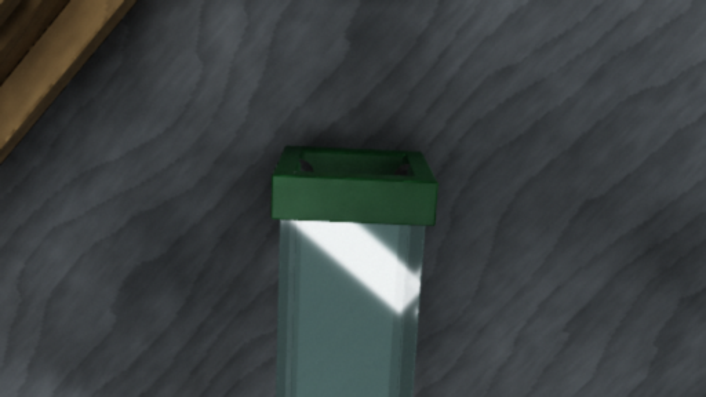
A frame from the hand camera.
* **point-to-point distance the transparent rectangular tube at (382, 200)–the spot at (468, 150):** 28 mm
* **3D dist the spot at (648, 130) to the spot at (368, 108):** 47 mm
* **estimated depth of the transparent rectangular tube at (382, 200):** 102 mm
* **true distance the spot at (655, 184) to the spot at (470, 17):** 43 mm
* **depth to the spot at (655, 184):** 126 mm
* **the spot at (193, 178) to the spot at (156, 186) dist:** 7 mm
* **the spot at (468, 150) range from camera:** 124 mm
